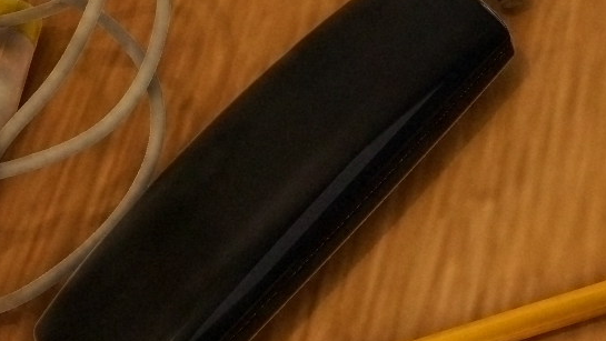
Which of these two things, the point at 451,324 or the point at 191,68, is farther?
the point at 191,68

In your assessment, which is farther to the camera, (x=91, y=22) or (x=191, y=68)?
(x=191, y=68)

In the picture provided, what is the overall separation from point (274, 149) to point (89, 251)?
2.45 inches

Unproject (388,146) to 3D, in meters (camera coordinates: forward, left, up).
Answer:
(0.342, -0.023, 0.007)

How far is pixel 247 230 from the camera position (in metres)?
0.336

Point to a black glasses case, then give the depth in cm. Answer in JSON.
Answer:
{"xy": [139, 334], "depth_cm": 33.0}

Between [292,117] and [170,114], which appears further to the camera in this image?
[170,114]

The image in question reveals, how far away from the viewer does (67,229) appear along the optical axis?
394 mm

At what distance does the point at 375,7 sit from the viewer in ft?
1.206

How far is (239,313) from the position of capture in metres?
0.330

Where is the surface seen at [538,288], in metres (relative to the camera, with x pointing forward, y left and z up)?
(0.334, -0.063, -0.031)

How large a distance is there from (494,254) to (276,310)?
61 millimetres

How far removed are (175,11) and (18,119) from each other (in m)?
0.093

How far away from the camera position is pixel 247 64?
40.6 cm

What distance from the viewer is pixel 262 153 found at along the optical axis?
0.348m

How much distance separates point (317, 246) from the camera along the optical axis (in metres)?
0.337

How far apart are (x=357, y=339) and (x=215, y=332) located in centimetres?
4.0

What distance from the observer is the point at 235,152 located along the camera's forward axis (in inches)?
13.86
